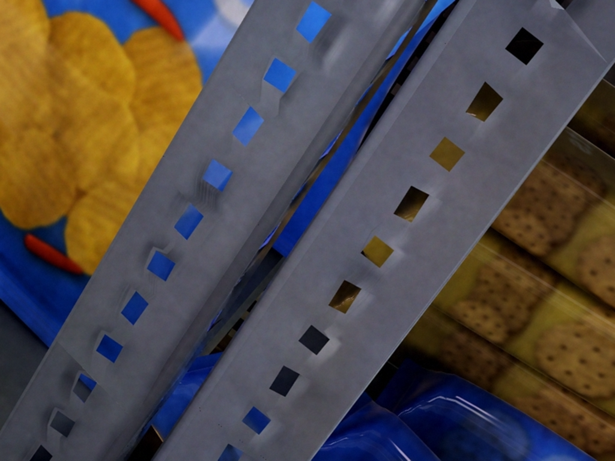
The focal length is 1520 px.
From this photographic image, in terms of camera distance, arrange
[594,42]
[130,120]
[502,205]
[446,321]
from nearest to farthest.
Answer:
[594,42] < [502,205] < [130,120] < [446,321]

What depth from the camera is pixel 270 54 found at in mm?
401

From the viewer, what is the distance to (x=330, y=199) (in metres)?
0.42

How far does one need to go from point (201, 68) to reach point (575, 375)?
0.771ft

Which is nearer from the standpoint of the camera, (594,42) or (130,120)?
(594,42)

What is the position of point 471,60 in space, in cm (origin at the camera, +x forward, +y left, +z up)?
(38.5, -4.2, 4.3)

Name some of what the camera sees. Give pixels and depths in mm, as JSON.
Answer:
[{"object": "metal shelf rack", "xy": [447, 238], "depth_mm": 410}]

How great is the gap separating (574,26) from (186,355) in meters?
0.16

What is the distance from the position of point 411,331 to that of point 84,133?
21.0 centimetres

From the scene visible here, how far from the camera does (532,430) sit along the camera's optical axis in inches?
24.70

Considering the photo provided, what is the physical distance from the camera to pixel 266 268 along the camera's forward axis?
0.67m

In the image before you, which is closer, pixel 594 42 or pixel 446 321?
pixel 594 42

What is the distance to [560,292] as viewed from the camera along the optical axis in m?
0.64

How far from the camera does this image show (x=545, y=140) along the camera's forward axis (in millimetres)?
387

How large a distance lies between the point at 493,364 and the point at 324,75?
305mm

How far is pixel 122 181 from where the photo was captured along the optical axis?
53.1cm

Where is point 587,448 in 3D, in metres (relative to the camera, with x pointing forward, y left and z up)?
(0.678, -0.125, -0.097)

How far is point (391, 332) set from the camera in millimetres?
429
